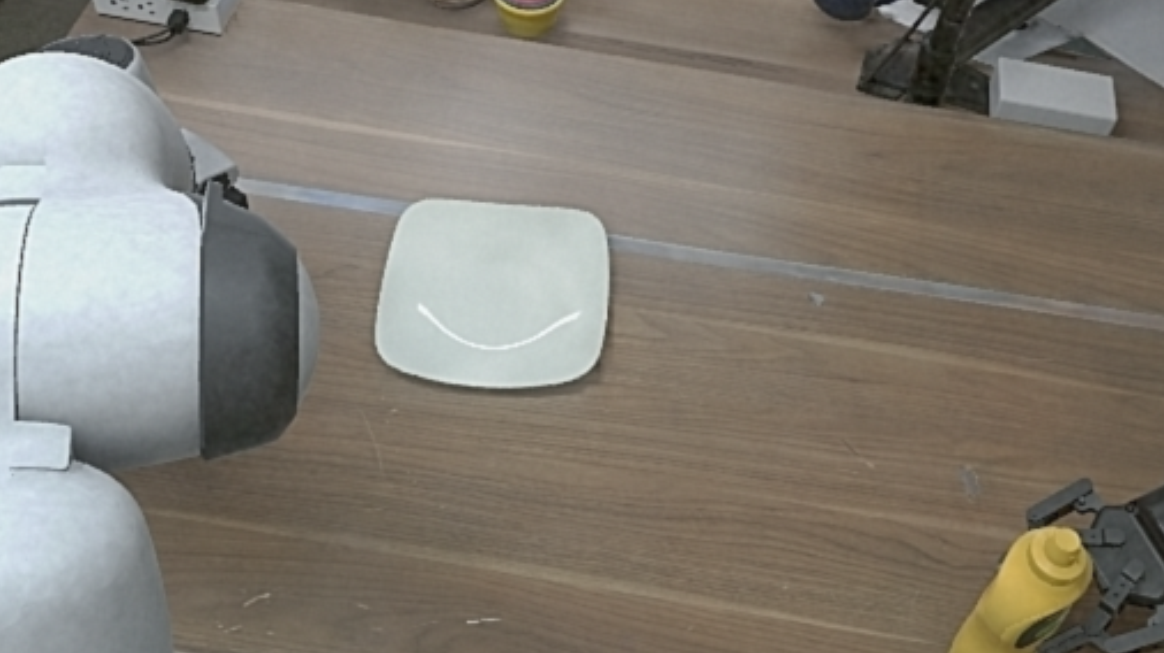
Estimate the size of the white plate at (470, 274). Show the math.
True size ≈ 21.1 cm
Opposite edges: (382, 287), (607, 304)
Apparent size = √((607 − 382)² + (304 − 287)²) = 226 px
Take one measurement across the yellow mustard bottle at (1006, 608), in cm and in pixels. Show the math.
True size ≈ 6.2 cm
Opposite edges: (982, 594), (1051, 636)
Apparent size = √((1051 − 982)² + (636 − 594)²) = 81 px
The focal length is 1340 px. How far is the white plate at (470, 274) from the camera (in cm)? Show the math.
Distance = focal length × true size ÷ apparent size = 1340 × 21.1 ÷ 226 = 125.1 cm
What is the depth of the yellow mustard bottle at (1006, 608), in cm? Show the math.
Distance = focal length × true size ÷ apparent size = 1340 × 6.2 ÷ 81 = 102.6 cm
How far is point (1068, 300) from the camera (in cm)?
135.9
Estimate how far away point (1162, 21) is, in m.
1.750
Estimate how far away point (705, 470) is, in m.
1.185
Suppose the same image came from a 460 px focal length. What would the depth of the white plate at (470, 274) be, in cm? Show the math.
Distance = focal length × true size ÷ apparent size = 460 × 21.1 ÷ 226 = 42.9 cm
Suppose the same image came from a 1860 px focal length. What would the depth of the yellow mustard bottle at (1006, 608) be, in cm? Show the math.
Distance = focal length × true size ÷ apparent size = 1860 × 6.2 ÷ 81 = 142.4 cm
